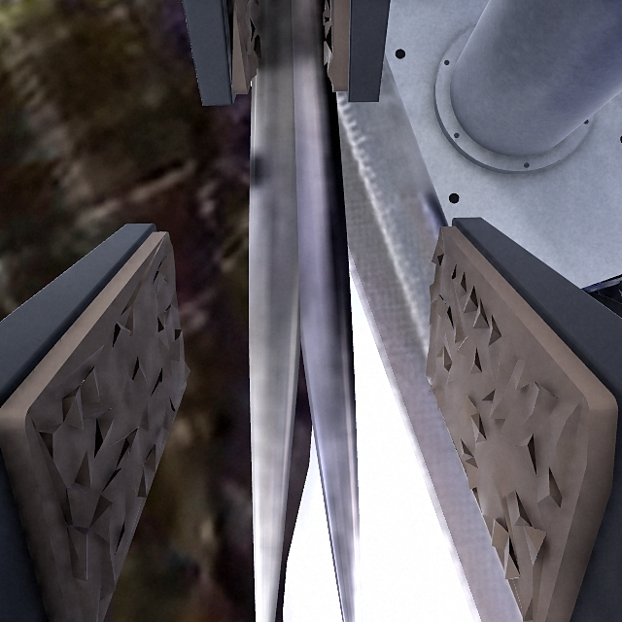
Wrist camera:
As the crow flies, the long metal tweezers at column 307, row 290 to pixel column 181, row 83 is 12.7 centimeters.
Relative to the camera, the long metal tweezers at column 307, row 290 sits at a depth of 8.8 centimeters.
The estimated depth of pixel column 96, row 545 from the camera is 4.9 centimeters.
